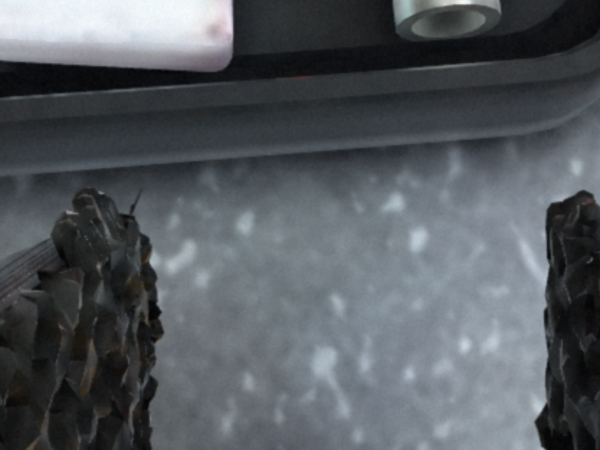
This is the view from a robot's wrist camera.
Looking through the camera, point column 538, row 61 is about 7.0 inches away.
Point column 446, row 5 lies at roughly 6.8 inches from the camera.
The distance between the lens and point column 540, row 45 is 7.5 inches.
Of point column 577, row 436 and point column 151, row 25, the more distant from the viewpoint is point column 151, row 25.
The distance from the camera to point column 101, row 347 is 3.5 inches.
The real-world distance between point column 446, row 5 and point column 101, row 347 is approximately 3.9 inches.
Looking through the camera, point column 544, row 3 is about 7.4 inches away.
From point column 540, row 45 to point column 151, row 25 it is 2.3 inches.
